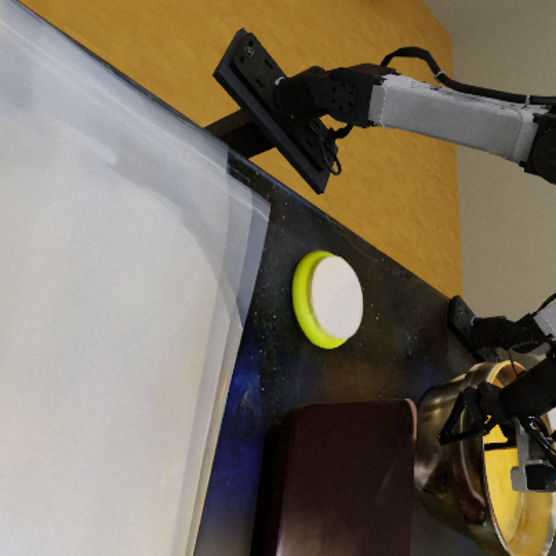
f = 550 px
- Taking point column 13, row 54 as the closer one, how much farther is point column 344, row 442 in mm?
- Around 180 millimeters.
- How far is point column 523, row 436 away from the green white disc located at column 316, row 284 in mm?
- Around 329 millimeters.
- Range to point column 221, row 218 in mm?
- Around 638 millimeters.
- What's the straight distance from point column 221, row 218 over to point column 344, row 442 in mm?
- Around 301 millimeters.
